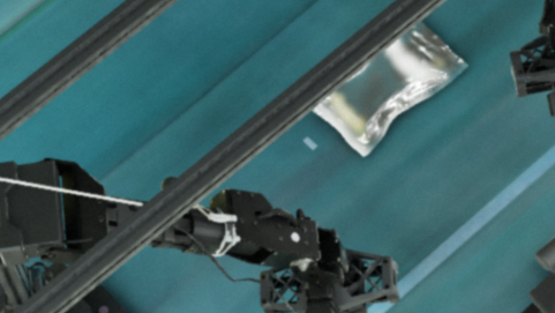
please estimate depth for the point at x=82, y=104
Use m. Looks like 3.18 m.
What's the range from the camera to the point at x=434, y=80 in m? Maybe 3.15 m.
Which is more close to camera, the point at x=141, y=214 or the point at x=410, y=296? The point at x=141, y=214 is nearer.
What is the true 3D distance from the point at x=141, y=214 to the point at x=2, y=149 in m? 1.18 m or so.
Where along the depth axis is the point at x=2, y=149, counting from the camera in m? It's about 3.16 m away.
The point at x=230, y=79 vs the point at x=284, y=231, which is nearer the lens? The point at x=284, y=231, I think.
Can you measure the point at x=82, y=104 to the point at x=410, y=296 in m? Just about 0.47 m.
